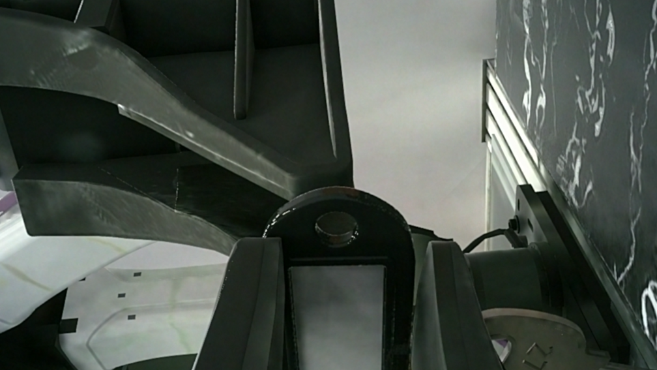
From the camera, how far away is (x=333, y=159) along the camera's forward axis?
0.150m

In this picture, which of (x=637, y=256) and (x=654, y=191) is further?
(x=637, y=256)

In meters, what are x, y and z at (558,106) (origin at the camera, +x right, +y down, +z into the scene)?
(0.164, -0.056, 0.519)

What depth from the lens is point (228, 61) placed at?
0.202m

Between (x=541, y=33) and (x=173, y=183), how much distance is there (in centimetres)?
40.8

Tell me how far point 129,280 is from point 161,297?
30 mm

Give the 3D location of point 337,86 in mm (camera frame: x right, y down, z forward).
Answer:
(2, -23, 172)

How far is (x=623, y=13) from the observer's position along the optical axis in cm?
38.8

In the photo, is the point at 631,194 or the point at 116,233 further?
the point at 631,194

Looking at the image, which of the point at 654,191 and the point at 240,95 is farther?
the point at 654,191

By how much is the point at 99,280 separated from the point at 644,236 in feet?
1.134

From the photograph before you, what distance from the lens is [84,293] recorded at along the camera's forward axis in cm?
49.7

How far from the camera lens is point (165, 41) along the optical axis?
208 mm

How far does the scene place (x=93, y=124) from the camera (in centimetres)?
22.5

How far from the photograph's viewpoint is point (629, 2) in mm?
379

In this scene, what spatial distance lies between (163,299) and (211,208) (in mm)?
315

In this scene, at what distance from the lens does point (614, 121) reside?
1.358 feet
